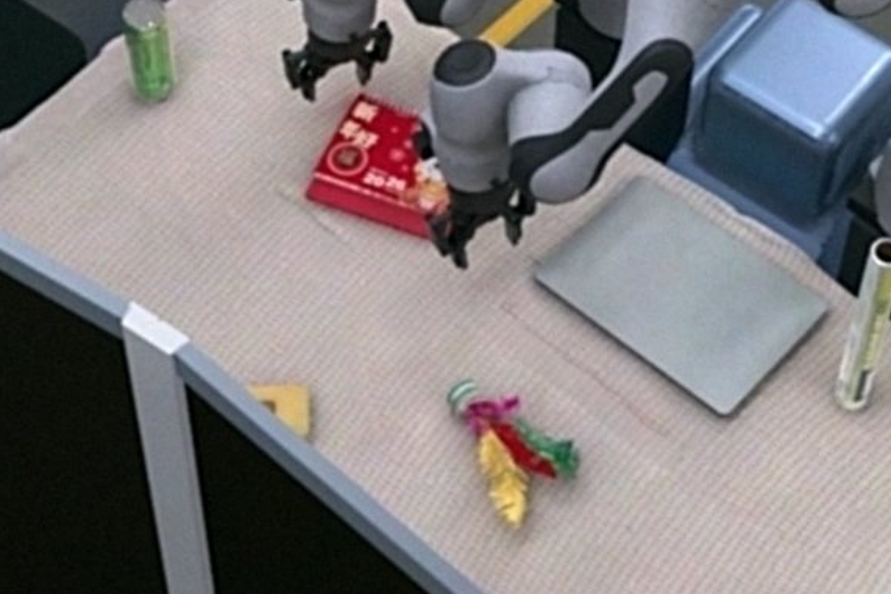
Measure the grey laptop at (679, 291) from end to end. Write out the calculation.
True size: about 30.1 cm
Endpoints: (586, 223), (778, 363)
Apparent size = sqrt((778 - 586)^2 + (363 - 223)^2) = 238 px
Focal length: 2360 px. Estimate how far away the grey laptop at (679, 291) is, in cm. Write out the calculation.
Distance = focal length * true size / apparent size = 2360 * 30.1 / 238 = 298.5 cm
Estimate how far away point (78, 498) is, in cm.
188.7
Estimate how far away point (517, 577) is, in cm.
262.0
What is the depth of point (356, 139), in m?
2.978
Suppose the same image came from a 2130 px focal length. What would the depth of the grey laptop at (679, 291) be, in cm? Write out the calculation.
Distance = focal length * true size / apparent size = 2130 * 30.1 / 238 = 269.4 cm
